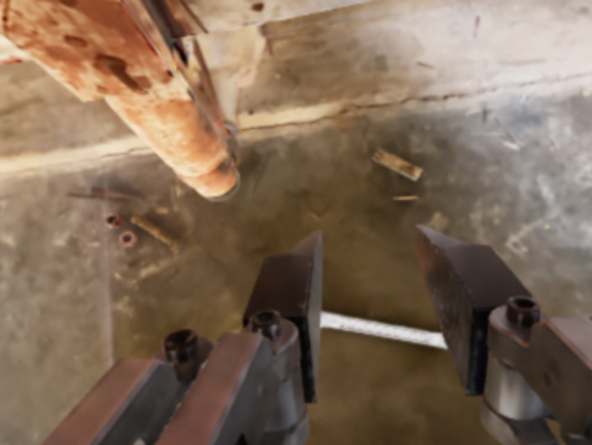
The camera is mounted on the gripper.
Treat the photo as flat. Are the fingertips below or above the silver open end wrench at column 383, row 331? Above.
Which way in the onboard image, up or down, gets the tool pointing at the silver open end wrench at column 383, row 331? Down.
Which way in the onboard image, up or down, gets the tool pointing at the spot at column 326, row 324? Down.
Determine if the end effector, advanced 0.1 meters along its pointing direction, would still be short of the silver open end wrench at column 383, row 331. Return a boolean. True
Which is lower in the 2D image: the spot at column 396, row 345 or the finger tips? The spot at column 396, row 345.
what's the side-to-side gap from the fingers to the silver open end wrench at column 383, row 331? Right: 0.039 meters.
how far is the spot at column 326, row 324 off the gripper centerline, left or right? Left: 0.021 meters.
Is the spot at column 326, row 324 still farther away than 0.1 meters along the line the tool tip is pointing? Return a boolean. True
